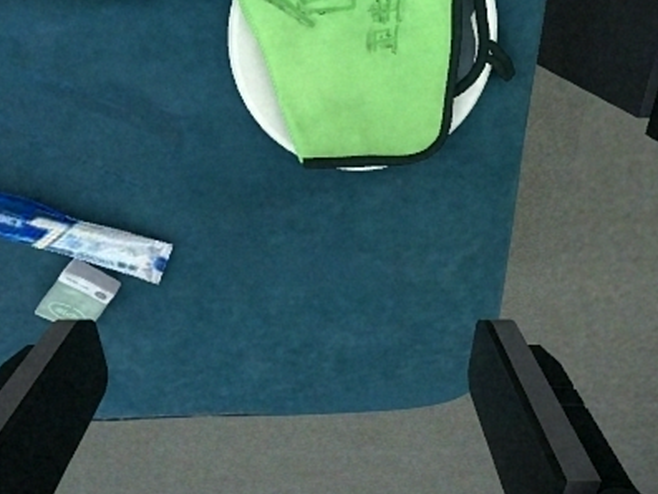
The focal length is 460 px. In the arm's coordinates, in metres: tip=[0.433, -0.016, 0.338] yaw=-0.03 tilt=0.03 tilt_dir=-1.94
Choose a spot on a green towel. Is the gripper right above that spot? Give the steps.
Green towel: pixel (391, 24)
Going straight down, the gripper lands at: (315, 69)
Error right in the picture: about 0.056 m
Error up in the picture: about 0.035 m
Picture right, in the arm's axes = (cos(yaw), sin(yaw)) = (cos(-0.03), sin(-0.03)) = (1.000, -0.030)
Picture up, in the arm's axes = (-sin(yaw), cos(yaw)) = (0.030, 1.000)
Move = error right * picture right + error up * picture up = 0.056 * (1.000, -0.030) + 0.035 * (0.030, 1.000) = (0.057, 0.033) m
New position = tip + move = (0.433, -0.016) + (0.057, 0.033) = (0.490, 0.017) m
Length of the move = sqrt(0.057^2 + 0.033^2) = 0.066 m
Lined up (within 0.02 m)? 0.066 >= 0.02, so no
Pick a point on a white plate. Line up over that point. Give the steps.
White plate: pixel (254, 75)
Going straight down, the gripper lands at: (315, 69)
Error right in the picture: about -0.050 m
Error up in the picture: about -0.005 m
Picture right, in the arm's axes = (cos(yaw), sin(yaw)) = (cos(-0.03), sin(-0.03)) = (1.000, -0.030)
Picture up, in the arm's axes = (-sin(yaw), cos(yaw)) = (0.030, 1.000)
Move = error right * picture right + error up * picture up = -0.050 * (1.000, -0.030) + (-0.005) * (0.030, 1.000) = (-0.050, -0.004) m
New position = tip + move = (0.433, -0.016) + (-0.050, -0.004) = (0.383, -0.020) m
Length of the move = sqrt((-0.050)^2 + (-0.004)^2) = 0.050 m
Already lined up (within 0.02 m)? 0.050 >= 0.02, so no
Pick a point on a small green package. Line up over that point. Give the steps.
Small green package: pixel (70, 297)
Going straight down, the gripper lands at: (315, 69)
Error right in the picture: about -0.248 m
Error up in the picture: about -0.225 m
Picture right, in the arm's axes = (cos(yaw), sin(yaw)) = (cos(-0.03), sin(-0.03)) = (1.000, -0.030)
Picture up, in the arm's axes = (-sin(yaw), cos(yaw)) = (0.030, 1.000)
Move = error right * picture right + error up * picture up = -0.248 * (1.000, -0.030) + (-0.225) * (0.030, 1.000) = (-0.255, -0.218) m
New position = tip + move = (0.433, -0.016) + (-0.255, -0.218) = (0.178, -0.234) m
Length of the move = sqrt((-0.255)^2 + (-0.218)^2) = 0.335 m
Already lined up (within 0.02 m)? 0.335 >= 0.02, so no
